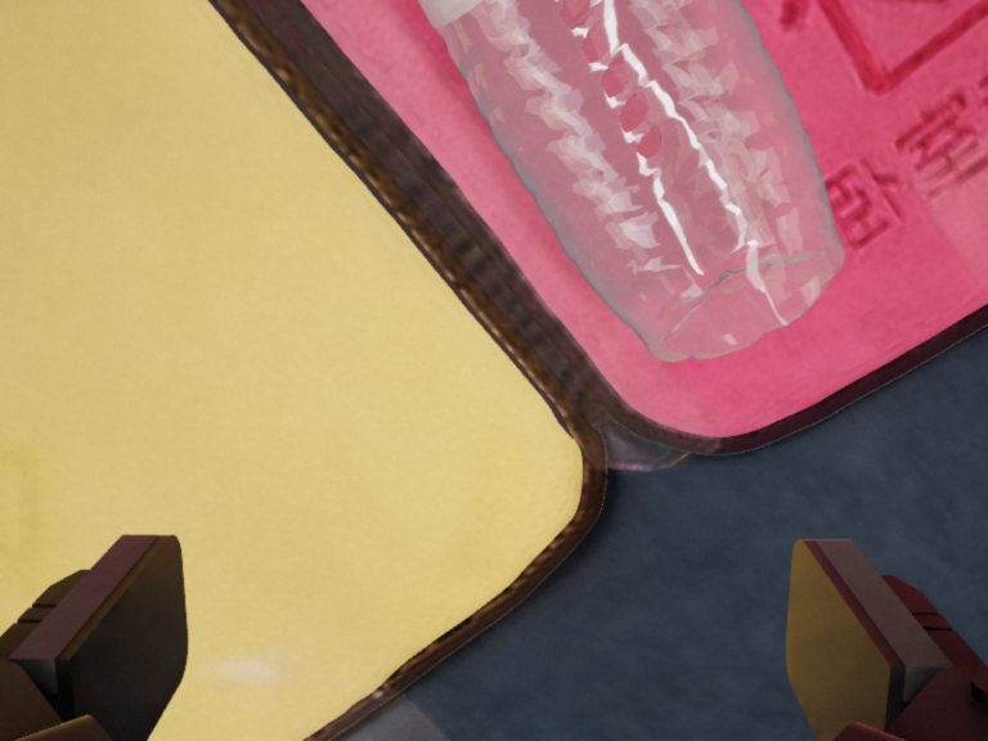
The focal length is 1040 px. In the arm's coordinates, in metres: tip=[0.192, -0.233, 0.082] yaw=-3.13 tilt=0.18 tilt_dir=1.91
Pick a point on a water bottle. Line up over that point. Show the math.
Water bottle: pixel (649, 178)
Going straight down, the gripper lands at: (464, 246)
Offset right in the picture ≈ 0.040 m
Offset up in the picture ≈ 0.035 m
Picture right, in the arm's axes = (cos(yaw), sin(yaw)) = (cos(-3.13), sin(-3.13)) = (-1.000, -0.012)
Picture up, in the arm's axes = (-sin(yaw), cos(yaw)) = (0.012, -1.000)
Move = offset right * picture right + offset up * picture up = 0.040 * (-1.000, -0.012) + 0.035 * (0.012, -1.000) = (-0.040, -0.035) m
New position = tip + move = (0.192, -0.233) + (-0.040, -0.035) = (0.152, -0.268) m
Distance to move = sqrt((-0.040)^2 + (-0.035)^2) = 0.053 m
Lined up before moving (within 0.02 m)? 0.053 >= 0.02, so no
